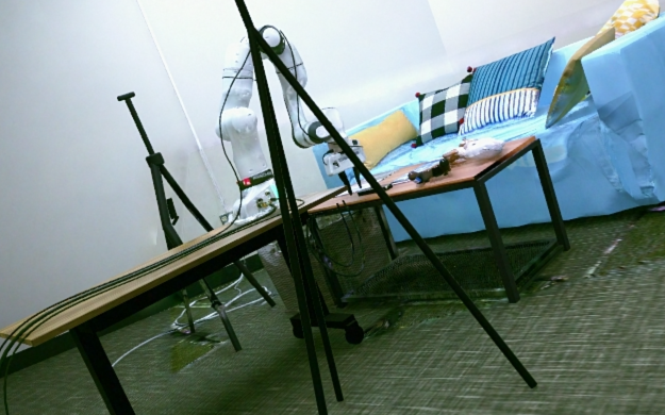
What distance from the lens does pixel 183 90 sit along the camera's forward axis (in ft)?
13.033

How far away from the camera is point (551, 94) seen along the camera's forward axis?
324.6cm

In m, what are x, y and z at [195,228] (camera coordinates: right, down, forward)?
(-0.888, 0.134, 4.095)

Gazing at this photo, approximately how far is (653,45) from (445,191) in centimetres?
100.1

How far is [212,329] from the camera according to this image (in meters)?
3.285

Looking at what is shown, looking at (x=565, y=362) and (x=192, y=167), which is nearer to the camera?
(x=565, y=362)

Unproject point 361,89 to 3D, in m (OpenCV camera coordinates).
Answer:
(0.185, -0.757, 4.072)

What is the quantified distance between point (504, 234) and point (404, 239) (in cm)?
60.4

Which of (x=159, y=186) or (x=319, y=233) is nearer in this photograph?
(x=319, y=233)

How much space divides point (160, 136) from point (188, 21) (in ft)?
2.409

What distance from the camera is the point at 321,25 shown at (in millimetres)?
3995

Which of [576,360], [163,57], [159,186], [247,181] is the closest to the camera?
[576,360]

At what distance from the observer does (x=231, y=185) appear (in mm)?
4079

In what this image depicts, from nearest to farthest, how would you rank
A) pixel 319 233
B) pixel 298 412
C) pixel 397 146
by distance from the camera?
pixel 298 412
pixel 319 233
pixel 397 146

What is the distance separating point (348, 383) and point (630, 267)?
39.30 inches

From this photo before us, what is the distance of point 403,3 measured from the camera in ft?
13.201

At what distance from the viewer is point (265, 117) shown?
1.652 m

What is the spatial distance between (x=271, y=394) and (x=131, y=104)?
1.558 meters

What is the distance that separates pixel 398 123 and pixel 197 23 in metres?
1.418

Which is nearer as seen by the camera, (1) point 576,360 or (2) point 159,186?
(1) point 576,360

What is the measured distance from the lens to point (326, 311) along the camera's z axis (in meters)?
2.438

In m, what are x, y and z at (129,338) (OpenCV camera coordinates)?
(-1.213, 0.785, 3.779)

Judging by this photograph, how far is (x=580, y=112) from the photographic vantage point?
2.624 meters
